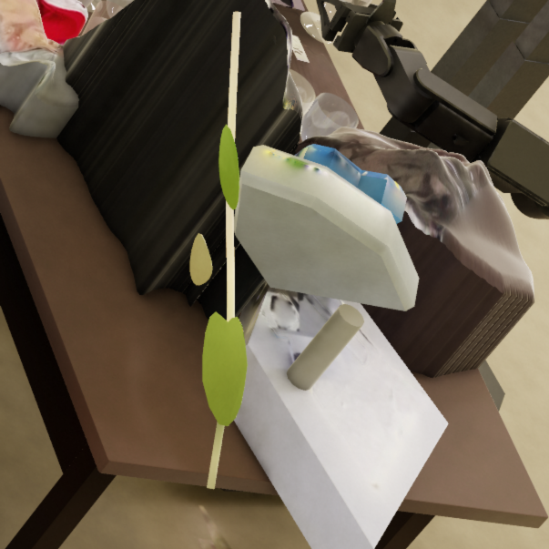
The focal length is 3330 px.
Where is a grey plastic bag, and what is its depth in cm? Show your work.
Location: (43, 109)
Opposite edges: (24, 49), (50, 138)
Size in the image = √((50 - 24)² + (138 - 49)²) = 93 px
Actual size ≈ 12.7 cm
Distance = focal length × actual size / size in the image = 3330 × 12.7 / 93 = 454.7 cm
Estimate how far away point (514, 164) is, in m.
4.966
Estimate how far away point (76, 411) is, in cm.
430.8
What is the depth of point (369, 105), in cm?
676.6
